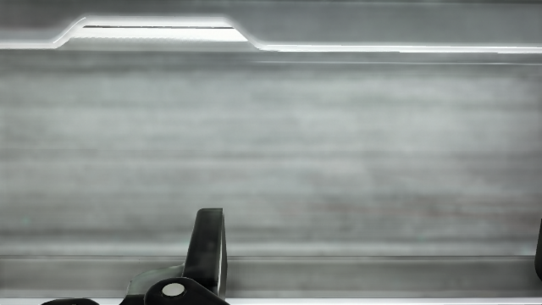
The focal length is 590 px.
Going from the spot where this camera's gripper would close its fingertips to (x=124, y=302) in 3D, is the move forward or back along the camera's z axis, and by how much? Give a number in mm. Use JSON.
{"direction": "back", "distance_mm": 53}

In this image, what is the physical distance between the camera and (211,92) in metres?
0.284

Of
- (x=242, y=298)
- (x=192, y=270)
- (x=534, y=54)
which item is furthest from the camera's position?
(x=534, y=54)

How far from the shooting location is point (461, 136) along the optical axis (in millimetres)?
289

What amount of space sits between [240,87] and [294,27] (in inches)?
4.40

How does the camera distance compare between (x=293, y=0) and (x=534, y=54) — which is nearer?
(x=293, y=0)

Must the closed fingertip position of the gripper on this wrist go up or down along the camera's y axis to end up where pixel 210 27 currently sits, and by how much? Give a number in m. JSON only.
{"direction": "up", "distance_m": 0.058}

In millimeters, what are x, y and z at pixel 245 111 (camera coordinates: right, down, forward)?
(-12, -20, 285)

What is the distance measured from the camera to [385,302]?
0.517 feet

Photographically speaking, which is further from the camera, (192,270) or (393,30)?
(393,30)

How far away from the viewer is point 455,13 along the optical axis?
0.174 metres

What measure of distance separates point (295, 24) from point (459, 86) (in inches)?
5.52

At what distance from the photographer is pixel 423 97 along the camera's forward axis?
0.286 meters

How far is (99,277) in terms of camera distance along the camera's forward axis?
162mm

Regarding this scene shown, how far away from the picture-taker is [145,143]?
0.938ft

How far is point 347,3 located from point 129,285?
0.330ft

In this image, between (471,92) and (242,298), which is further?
(471,92)

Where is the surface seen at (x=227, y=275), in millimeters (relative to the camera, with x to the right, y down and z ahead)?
(-12, 34, 163)

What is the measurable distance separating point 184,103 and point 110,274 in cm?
13.4

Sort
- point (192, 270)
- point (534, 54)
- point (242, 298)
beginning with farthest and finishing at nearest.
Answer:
point (534, 54) > point (242, 298) > point (192, 270)

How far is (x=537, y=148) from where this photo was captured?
0.953 ft

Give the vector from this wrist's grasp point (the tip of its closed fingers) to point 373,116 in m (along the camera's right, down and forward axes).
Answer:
(0.020, -0.036, 0.114)

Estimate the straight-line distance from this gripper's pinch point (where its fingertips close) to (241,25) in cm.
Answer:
6.8

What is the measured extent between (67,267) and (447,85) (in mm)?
198

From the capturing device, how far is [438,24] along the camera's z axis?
0.175 meters

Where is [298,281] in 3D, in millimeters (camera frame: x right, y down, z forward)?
(8, 35, 162)
